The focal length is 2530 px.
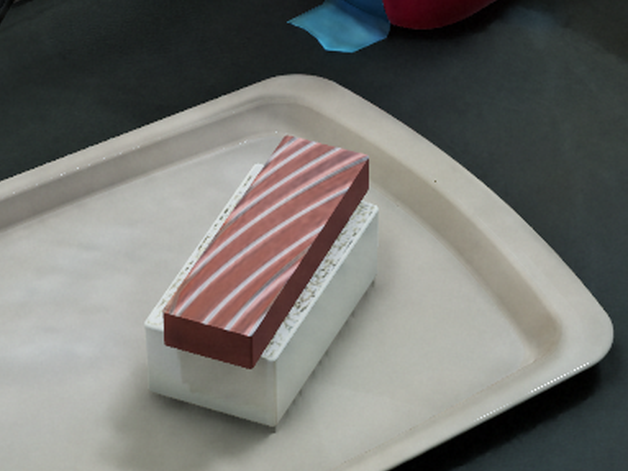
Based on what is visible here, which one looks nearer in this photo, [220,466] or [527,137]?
[220,466]

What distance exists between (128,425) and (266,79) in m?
0.140

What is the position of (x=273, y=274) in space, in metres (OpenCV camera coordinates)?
(-0.010, 0.010, 0.620)

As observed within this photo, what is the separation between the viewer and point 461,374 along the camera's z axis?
64.4cm

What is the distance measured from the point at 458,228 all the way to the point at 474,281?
0.017 meters

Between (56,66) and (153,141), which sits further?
(56,66)

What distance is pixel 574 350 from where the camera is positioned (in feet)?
2.099

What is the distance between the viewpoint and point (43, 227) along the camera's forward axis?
0.691m

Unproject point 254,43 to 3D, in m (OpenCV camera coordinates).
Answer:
(-0.018, -0.058, 0.763)

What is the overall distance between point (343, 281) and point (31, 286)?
0.086 metres

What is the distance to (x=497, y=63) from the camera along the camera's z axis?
75.5 cm

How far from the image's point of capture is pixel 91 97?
2.435 feet

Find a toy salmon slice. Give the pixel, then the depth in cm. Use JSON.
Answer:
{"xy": [302, 224], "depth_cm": 63.5}

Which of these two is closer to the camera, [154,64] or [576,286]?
[576,286]

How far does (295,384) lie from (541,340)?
0.066 meters

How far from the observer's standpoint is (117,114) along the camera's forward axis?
73.6cm

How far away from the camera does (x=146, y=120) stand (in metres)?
0.734

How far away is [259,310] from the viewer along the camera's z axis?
61.0 cm
